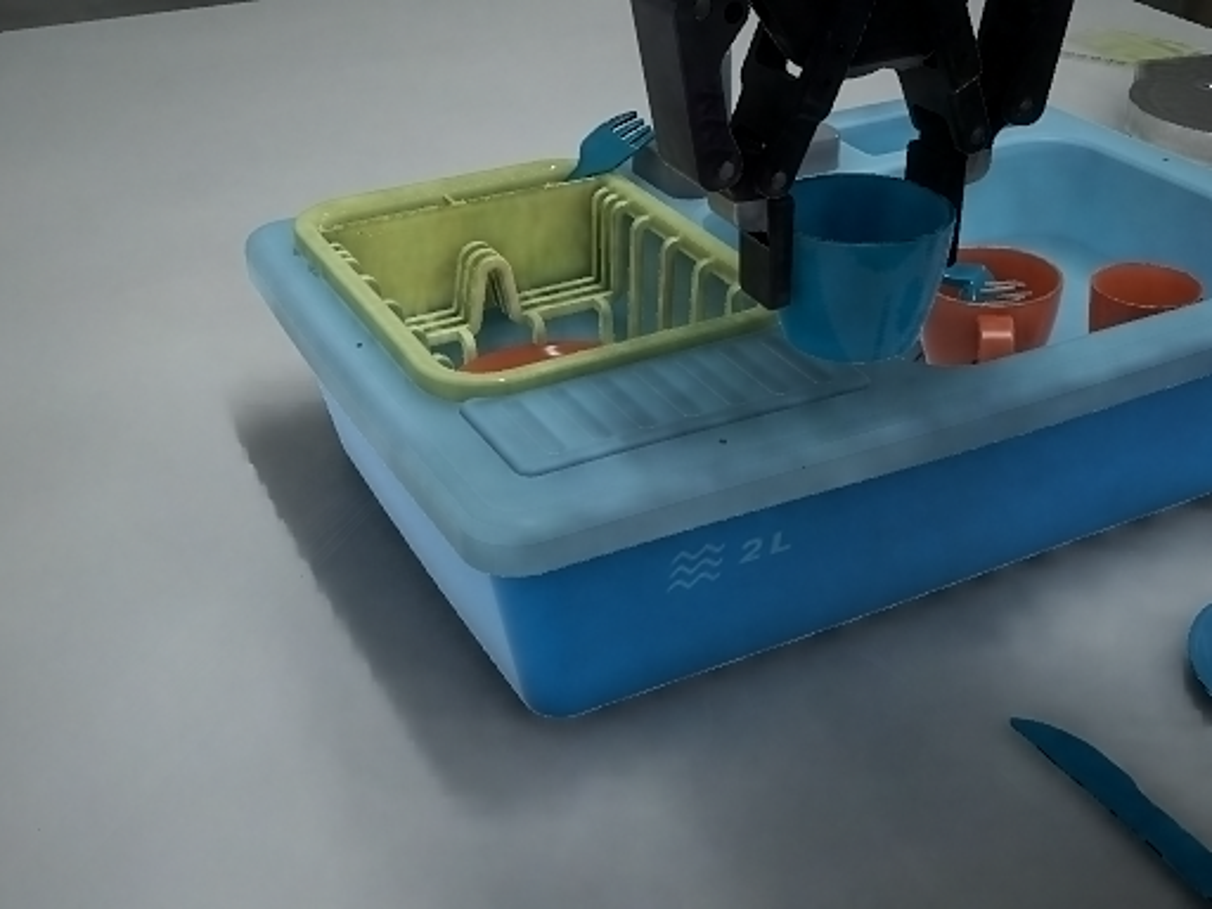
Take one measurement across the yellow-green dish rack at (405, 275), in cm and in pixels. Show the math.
Physical span: about 14.3 cm
Edges: (350, 310), (719, 240)
Apparent span = sqrt((719 - 350)^2 + (310 - 240)^2) = 376 px
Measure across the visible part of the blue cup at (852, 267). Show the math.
Physical span: about 4.6 cm
Edges: (793, 261), (941, 276)
Apparent span = sqrt((941 - 793)^2 + (276 - 261)^2) = 149 px
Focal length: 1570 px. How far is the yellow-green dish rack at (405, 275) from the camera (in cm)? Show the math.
Depth = focal length * physical span / apparent span = 1570 * 14.3 / 376 = 59.7 cm
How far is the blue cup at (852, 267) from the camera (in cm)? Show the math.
Depth = focal length * physical span / apparent span = 1570 * 4.6 / 149 = 48.5 cm
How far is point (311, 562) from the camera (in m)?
0.609
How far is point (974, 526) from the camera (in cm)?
56.2
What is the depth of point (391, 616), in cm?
57.7
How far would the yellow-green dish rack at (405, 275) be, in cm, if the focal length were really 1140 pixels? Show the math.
Depth = focal length * physical span / apparent span = 1140 * 14.3 / 376 = 43.4 cm
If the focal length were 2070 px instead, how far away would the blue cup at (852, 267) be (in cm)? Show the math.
Depth = focal length * physical span / apparent span = 2070 * 4.6 / 149 = 63.9 cm
